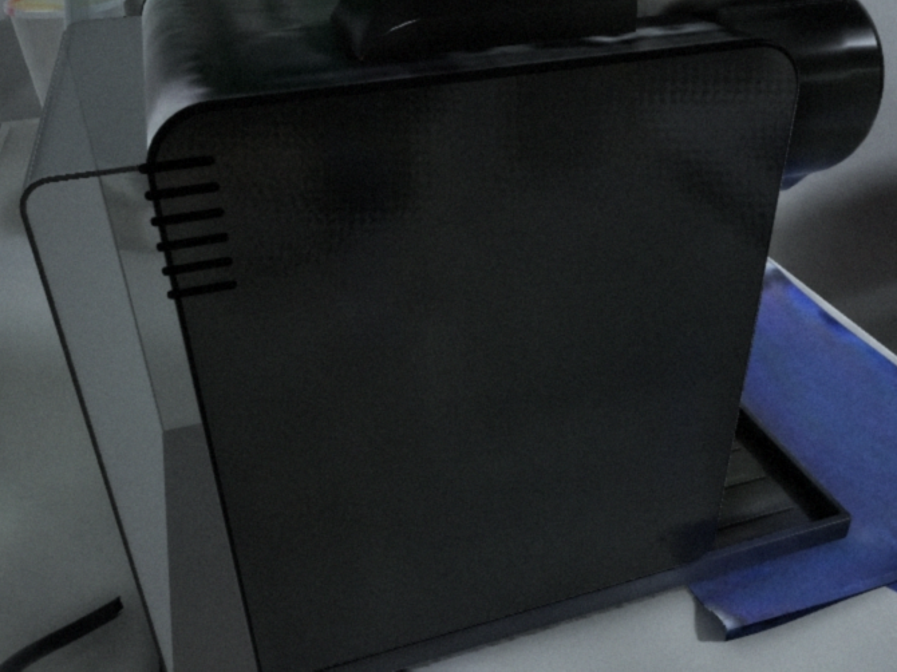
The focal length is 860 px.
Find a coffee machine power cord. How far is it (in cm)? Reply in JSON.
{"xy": [68, 632], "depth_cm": 33.9}
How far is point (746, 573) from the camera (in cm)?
38.6
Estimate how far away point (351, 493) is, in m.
0.29
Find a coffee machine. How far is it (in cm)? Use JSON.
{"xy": [372, 358], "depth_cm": 26.7}
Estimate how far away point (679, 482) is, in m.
0.34
